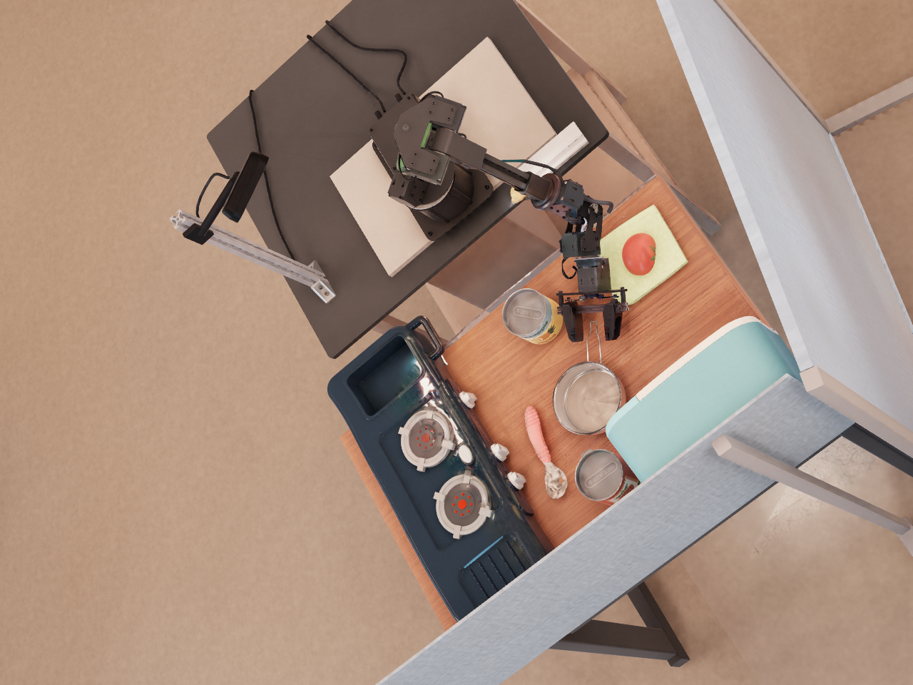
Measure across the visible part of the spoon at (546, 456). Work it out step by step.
Real size ≈ 13.1 cm
Opposite edges: (530, 406), (560, 496)
Size in the image = √((560 − 530)² + (496 − 406)²) = 95 px
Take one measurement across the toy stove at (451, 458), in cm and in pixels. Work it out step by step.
Real size ≈ 16.9 cm
Opposite edges: (385, 497), (490, 437)
Size in the image = √((490 − 385)² + (497 − 437)²) = 121 px
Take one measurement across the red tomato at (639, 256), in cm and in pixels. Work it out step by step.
Real size ≈ 5.5 cm
Opposite edges: (639, 233), (639, 275)
Size in the image = 275 − 233 = 42 px
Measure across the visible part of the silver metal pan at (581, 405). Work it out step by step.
Real size ≈ 8.9 cm
Opposite edges: (568, 368), (626, 400)
Size in the image = √((626 − 568)² + (400 − 368)²) = 66 px
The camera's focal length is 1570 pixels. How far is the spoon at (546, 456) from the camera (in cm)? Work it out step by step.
Depth = focal length × real size ÷ size in the image = 1570 × 13.1 ÷ 95 = 216.5 cm
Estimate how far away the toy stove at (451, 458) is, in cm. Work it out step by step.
Depth = focal length × real size ÷ size in the image = 1570 × 16.9 ÷ 121 = 219.3 cm
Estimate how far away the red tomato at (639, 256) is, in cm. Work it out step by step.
Depth = focal length × real size ÷ size in the image = 1570 × 5.5 ÷ 42 = 205.6 cm
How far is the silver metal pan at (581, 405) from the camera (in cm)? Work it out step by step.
Depth = focal length × real size ÷ size in the image = 1570 × 8.9 ÷ 66 = 211.7 cm
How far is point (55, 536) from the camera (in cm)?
345.1
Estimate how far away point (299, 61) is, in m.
2.469
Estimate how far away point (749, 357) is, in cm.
183.8
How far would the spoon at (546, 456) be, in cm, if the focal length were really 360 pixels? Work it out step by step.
Depth = focal length × real size ÷ size in the image = 360 × 13.1 ÷ 95 = 49.6 cm
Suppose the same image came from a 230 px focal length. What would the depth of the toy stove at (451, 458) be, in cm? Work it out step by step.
Depth = focal length × real size ÷ size in the image = 230 × 16.9 ÷ 121 = 32.1 cm
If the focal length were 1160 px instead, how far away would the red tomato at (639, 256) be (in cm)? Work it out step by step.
Depth = focal length × real size ÷ size in the image = 1160 × 5.5 ÷ 42 = 151.9 cm
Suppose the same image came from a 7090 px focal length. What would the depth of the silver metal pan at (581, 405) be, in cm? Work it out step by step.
Depth = focal length × real size ÷ size in the image = 7090 × 8.9 ÷ 66 = 956.1 cm
